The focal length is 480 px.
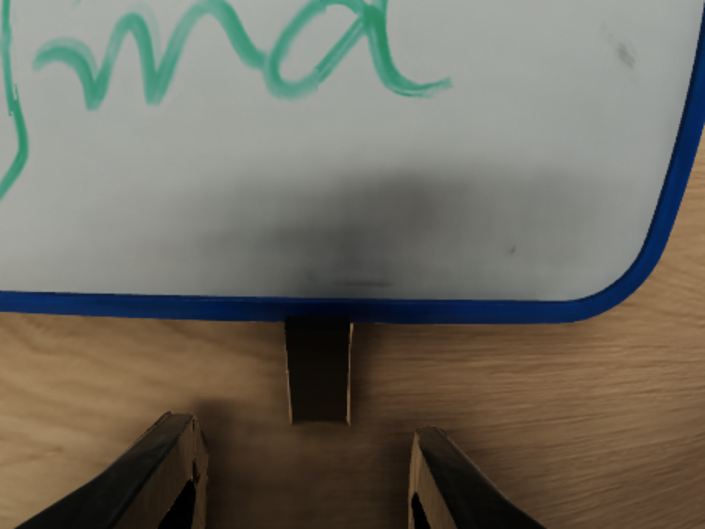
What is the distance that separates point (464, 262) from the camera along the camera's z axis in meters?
0.09

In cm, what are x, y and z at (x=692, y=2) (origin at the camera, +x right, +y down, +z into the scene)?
(6.0, -4.8, 6.1)

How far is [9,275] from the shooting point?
8.9cm

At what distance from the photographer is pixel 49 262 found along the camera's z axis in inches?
3.45

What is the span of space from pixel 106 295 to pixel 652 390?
0.453 ft

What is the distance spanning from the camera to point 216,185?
0.264ft

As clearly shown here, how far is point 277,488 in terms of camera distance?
0.10m

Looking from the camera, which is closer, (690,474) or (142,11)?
(142,11)

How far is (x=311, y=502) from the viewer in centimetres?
9.6

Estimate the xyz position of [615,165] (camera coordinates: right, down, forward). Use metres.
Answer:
(0.049, -0.019, 0.079)

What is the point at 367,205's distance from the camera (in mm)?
83

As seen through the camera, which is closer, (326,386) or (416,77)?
(416,77)

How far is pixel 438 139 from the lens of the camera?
0.253 ft

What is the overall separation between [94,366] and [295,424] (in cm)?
5.5

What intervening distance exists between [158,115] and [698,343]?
15.1 cm

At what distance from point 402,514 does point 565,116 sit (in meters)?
0.09

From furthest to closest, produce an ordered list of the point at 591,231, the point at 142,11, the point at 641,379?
the point at 641,379 → the point at 591,231 → the point at 142,11
